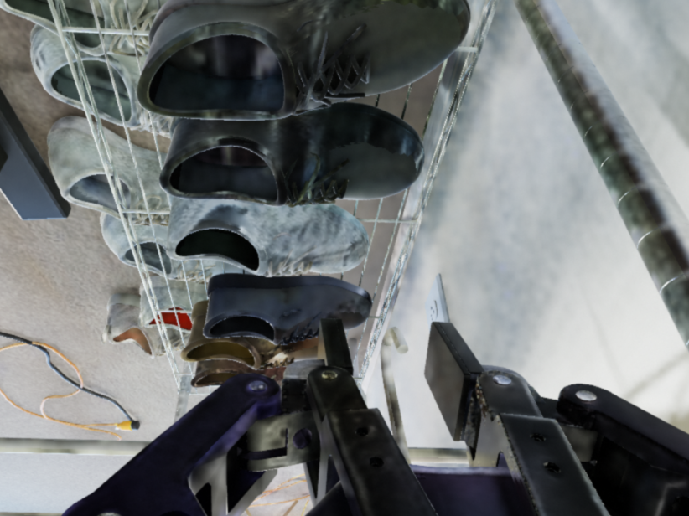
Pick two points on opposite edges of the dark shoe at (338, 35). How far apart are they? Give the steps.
Physical size ≈ 26.8 cm
Endpoints: (141, 70), (470, 13)
Apparent size = √((470 - 141)² + (70 - 13)²) = 334 px
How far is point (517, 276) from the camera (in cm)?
43.7
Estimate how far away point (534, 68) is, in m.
0.414
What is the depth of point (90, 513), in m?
0.079
